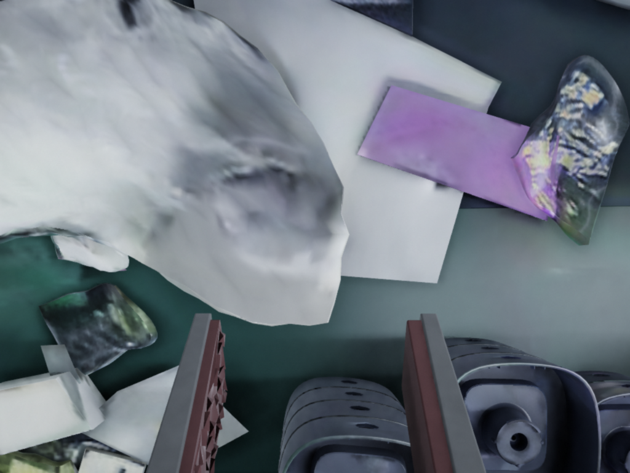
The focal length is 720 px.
What distance separates the purple paper slip near [466, 150] from the camera? Answer in millimetres. Number only.
Answer: 498
Seen from the camera, which is farther off, the surface at [473, 407] or the small crumpled clear bag near [589, 145]?
Answer: small crumpled clear bag near [589, 145]
Let me know the depth of the white box near [43, 403]. Answer in millimetres. Number only.
Answer: 440
Report the depth value at the surface at [157, 233]. Answer in millimetres. Number only.
Answer: 431
How far do you reckon the purple paper slip near [466, 150] is from the white box near [43, 403]? Answer in millimetres. Number only.
Answer: 318
What distance separates the surface at [456, 334] from the camera? Answer in millimetres. Number only.
Answer: 499
The surface at [123, 73] to the small crumpled clear bag near [589, 145], how far? Answer in millimetres. Number only.
Answer: 314
